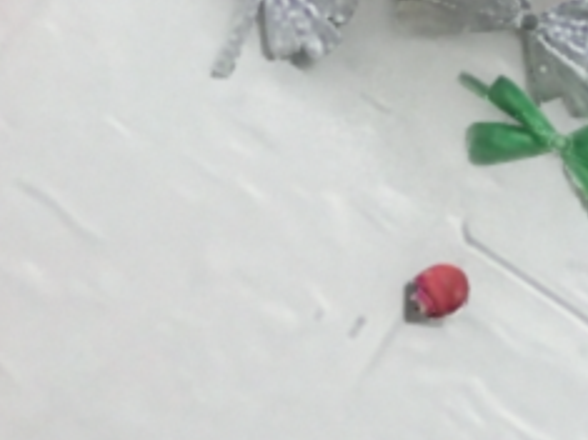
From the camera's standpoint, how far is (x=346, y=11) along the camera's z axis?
1.006 ft

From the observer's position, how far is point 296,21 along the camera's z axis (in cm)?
30.6

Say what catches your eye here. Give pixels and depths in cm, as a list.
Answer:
- red bead (441, 283): 30.1 cm

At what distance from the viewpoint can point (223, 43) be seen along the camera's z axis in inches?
12.08

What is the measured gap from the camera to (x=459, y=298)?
0.303 metres

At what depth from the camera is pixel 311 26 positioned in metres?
0.305
